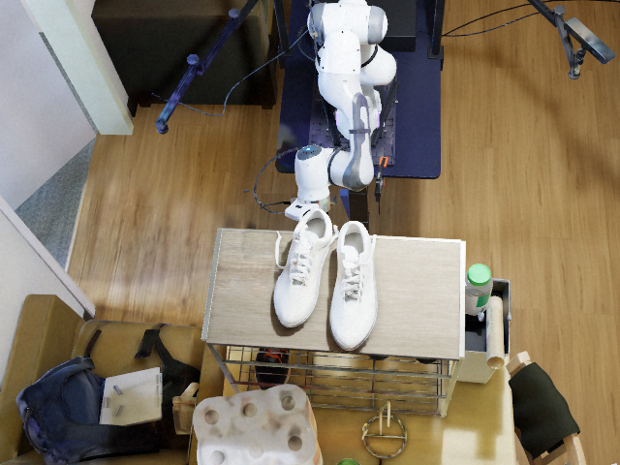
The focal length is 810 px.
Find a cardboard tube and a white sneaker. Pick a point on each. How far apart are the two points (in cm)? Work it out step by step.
Cardboard tube: pixel (497, 315), depth ≈ 223.2 cm
White sneaker: pixel (311, 256), depth ≈ 193.3 cm
Gap across the image ≈ 53.8 cm
Depth gap = 223.2 − 193.3 = 29.9 cm
Total distance = √(gap across the image² + depth gap²) = √(53.8² + 29.9²) = 61.6 cm
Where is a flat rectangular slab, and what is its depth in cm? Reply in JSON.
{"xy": [139, 402], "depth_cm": 271.4}
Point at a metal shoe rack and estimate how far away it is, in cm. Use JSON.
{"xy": [246, 268], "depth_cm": 203.6}
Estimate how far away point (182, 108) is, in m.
3.953
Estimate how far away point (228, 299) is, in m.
2.004
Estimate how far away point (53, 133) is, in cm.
365.6
